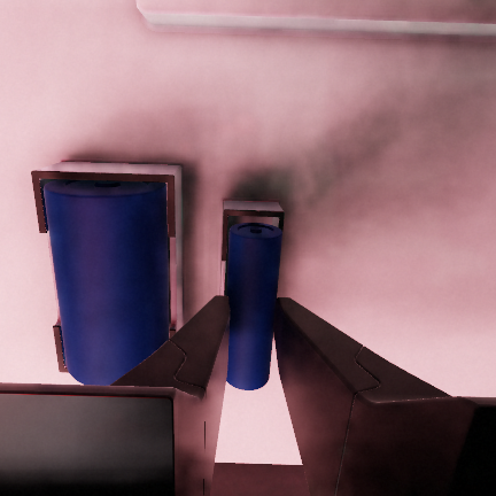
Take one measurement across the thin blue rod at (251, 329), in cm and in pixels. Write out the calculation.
Actual span ≈ 5.1 cm
Opposite edges: (249, 390), (256, 222)
Apparent span = √((256 - 249)² + (390 - 222)²) = 168 px
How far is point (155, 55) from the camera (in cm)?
10.8
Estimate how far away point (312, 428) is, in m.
0.076
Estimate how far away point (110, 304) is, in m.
0.100
